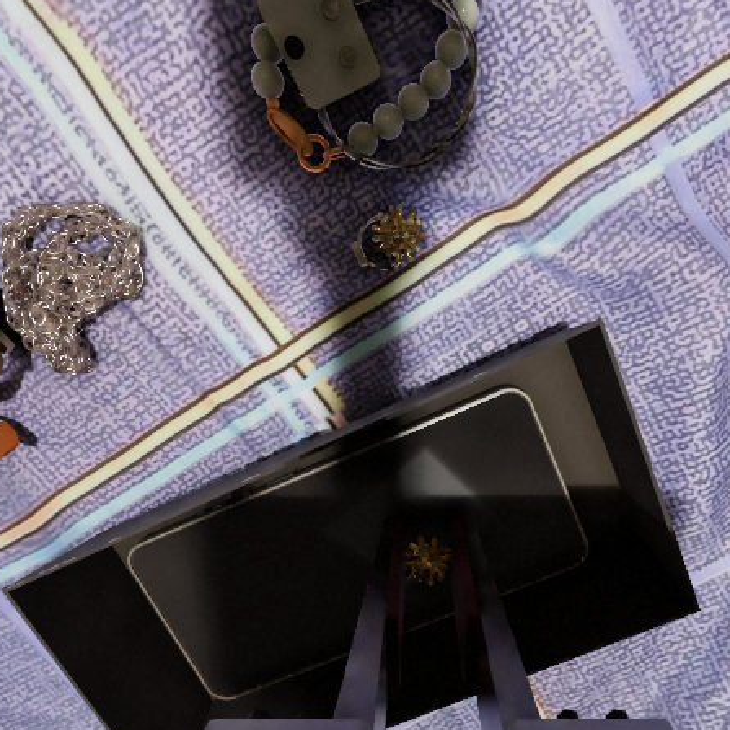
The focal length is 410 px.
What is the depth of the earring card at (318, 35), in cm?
11.9
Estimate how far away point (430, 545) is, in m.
0.130
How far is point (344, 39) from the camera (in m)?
0.119
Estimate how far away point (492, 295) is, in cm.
14.8
